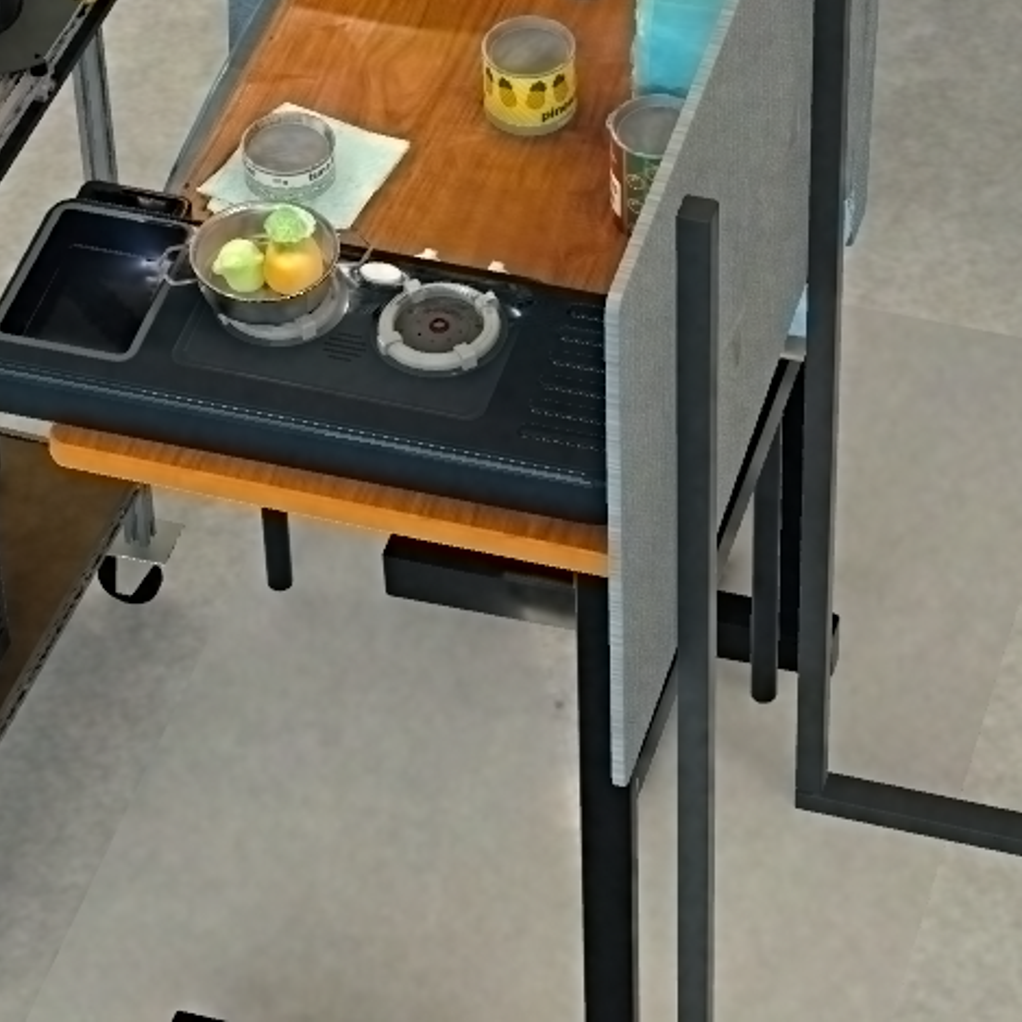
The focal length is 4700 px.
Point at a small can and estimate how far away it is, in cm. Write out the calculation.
Location: (308, 162)
Edge pixels: (241, 156), (335, 156)
Apparent span = 335 - 241 = 94 px
Real span: about 6.5 cm
Distance = focal length * real span / apparent span = 4700 * 6.5 / 94 = 325.0 cm
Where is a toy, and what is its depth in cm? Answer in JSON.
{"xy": [282, 271], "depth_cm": 311.5}
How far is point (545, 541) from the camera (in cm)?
303.3
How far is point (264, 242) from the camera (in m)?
3.169
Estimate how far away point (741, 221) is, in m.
3.091
